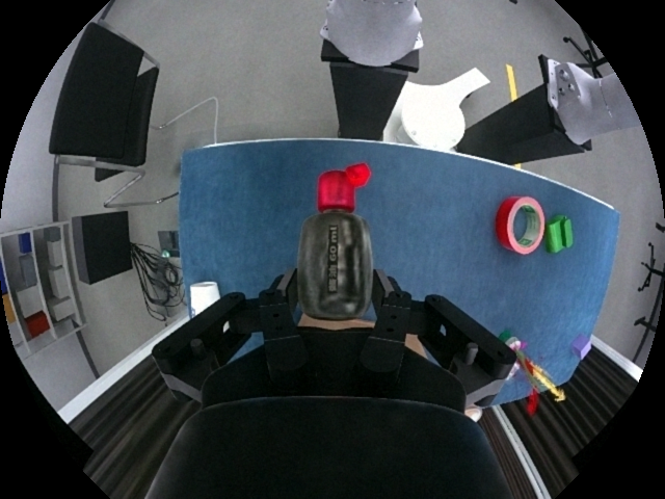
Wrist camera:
1. The small bottle at pixel x=344, y=296 is it farther from camera than the colourful toy at pixel x=535, y=378? Reply YES or NO.
NO
2. What distance separates the green toy block at pixel x=552, y=234 from the camera (metres)? Digits only.
0.312
3. Out of the purple block at pixel x=574, y=344 and the spot at x=111, y=259, which one is the farther away?
spot at x=111, y=259
